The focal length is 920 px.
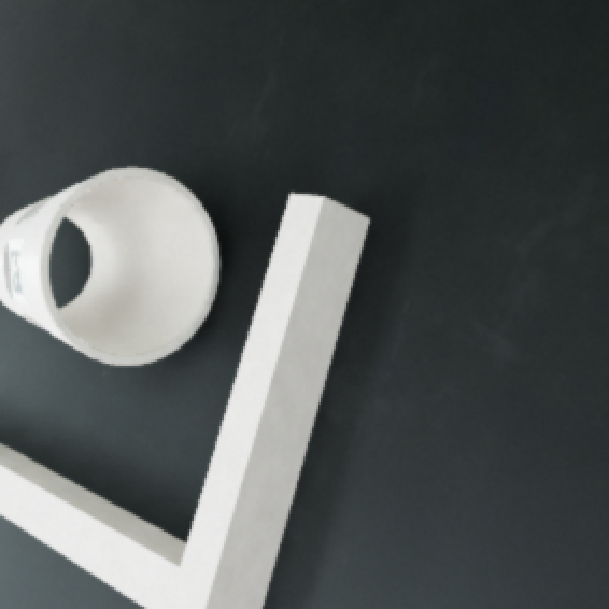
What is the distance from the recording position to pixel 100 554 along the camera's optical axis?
0.395 meters

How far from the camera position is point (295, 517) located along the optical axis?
1.205 feet

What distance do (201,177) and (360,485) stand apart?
0.189 metres

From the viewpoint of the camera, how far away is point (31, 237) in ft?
1.307

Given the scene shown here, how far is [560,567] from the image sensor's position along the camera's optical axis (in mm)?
289

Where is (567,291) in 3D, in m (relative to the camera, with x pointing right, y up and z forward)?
(0.089, 0.005, 0.308)

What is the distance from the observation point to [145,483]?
43.4 centimetres

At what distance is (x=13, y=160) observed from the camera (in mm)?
608

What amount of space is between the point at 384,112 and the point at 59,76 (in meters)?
0.293

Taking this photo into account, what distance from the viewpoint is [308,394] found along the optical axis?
36.7 cm

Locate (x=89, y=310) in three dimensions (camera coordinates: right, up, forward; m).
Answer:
(-0.109, -0.002, 0.477)

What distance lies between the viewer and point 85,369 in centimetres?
49.1

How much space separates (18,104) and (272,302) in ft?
1.143
